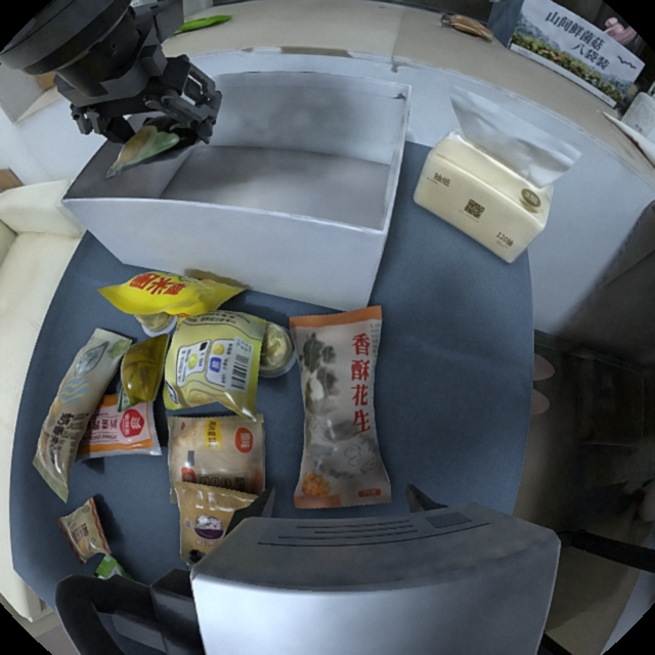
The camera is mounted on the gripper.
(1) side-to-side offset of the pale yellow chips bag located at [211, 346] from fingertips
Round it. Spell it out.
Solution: nine centimetres to the left
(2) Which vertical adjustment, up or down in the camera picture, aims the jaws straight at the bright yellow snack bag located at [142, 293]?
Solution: up
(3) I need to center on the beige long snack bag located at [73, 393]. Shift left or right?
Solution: left
